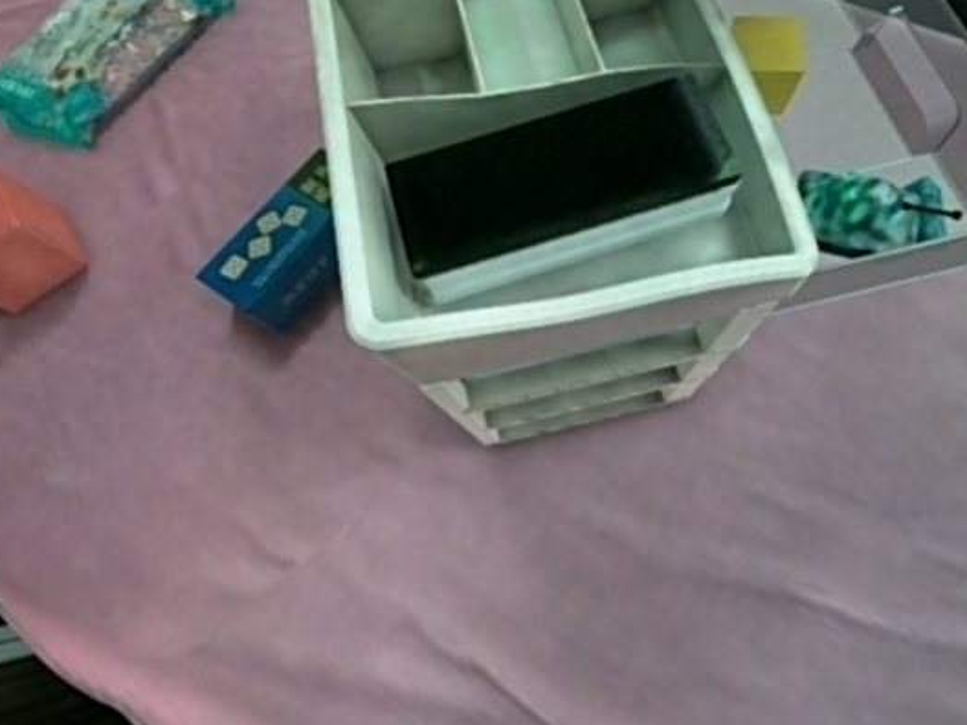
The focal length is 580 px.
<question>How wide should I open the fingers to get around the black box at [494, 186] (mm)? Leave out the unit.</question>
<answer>54</answer>
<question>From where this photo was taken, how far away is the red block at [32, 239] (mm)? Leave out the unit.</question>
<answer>436</answer>
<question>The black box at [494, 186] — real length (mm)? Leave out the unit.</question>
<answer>119</answer>
